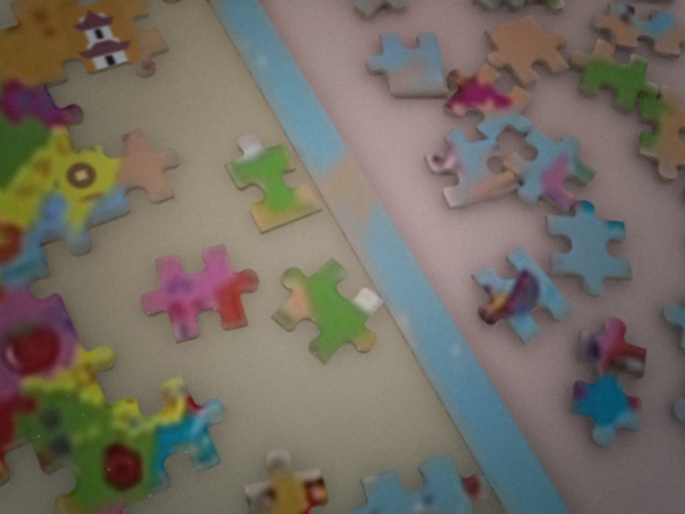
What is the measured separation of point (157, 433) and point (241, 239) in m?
0.064

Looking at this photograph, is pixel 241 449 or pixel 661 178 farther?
pixel 661 178

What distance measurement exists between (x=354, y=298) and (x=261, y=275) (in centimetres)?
2.9

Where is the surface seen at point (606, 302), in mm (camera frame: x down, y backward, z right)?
(15, -266, 84)

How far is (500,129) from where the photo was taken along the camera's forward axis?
0.287m

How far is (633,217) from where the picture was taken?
0.283 m

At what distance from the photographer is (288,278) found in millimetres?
247

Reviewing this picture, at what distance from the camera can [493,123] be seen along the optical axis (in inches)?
11.31

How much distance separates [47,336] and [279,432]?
0.069m

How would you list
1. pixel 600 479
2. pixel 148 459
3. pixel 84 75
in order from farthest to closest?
pixel 84 75
pixel 600 479
pixel 148 459

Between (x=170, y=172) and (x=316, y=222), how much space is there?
0.048m

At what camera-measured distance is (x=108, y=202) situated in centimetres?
25.0

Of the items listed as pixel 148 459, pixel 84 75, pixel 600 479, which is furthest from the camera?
pixel 84 75

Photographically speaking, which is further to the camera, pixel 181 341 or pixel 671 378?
pixel 671 378

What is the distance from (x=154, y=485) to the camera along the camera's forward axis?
215 mm

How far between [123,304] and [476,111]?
0.139 m

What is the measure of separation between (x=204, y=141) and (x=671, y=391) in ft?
0.540

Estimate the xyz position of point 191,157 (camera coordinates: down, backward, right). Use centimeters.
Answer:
(-3.1, -26.3, -4.8)

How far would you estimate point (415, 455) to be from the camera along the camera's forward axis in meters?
0.231

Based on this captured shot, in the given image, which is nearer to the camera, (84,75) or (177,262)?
(177,262)

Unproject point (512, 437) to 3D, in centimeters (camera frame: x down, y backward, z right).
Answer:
(5.1, -23.5, 4.8)

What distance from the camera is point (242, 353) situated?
23.7cm

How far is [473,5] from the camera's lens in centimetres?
31.7
